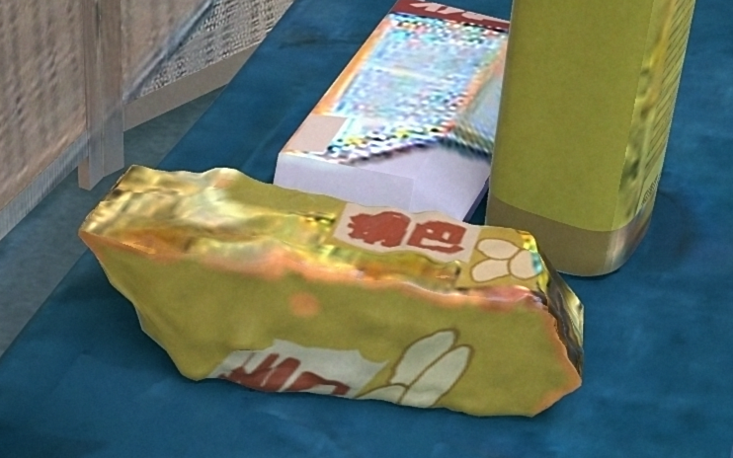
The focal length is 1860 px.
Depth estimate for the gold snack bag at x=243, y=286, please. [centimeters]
65.3 cm
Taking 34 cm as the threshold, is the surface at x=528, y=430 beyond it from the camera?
yes
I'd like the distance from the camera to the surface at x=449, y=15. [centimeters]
83.4 cm
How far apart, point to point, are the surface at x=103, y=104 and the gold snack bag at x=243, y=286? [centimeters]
136.5 cm
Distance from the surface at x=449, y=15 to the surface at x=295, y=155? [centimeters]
12.5 cm
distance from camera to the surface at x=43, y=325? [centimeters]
70.3 cm
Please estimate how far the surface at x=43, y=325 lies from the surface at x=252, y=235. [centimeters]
9.9 cm
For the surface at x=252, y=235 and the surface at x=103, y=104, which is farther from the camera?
the surface at x=103, y=104
